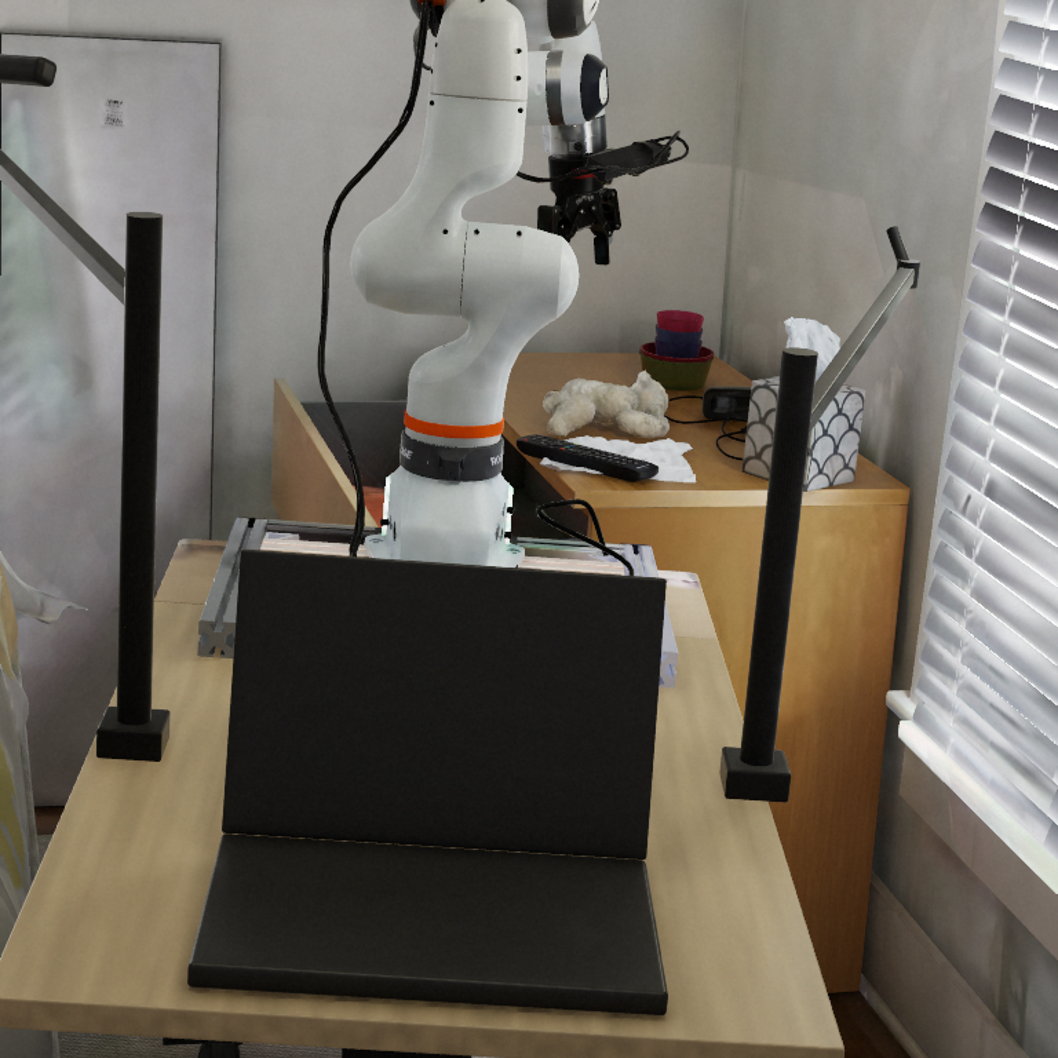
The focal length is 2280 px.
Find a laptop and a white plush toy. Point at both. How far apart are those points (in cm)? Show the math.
Laptop: pixel (452, 695), depth ~ 192.4 cm
White plush toy: pixel (635, 412), depth ~ 327.7 cm
Offset across the image ~ 37.6 cm
Depth offset = 327.7 - 192.4 = 135.3 cm
Straight-line distance = sqrt(offset across the image**2 + depth offset**2) = sqrt(37.6**2 + 135.3**2) = 140.4 cm
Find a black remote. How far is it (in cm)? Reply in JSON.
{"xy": [551, 449], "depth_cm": 311.4}
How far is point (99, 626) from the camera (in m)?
3.722
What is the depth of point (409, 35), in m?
3.641
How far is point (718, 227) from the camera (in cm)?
386.1
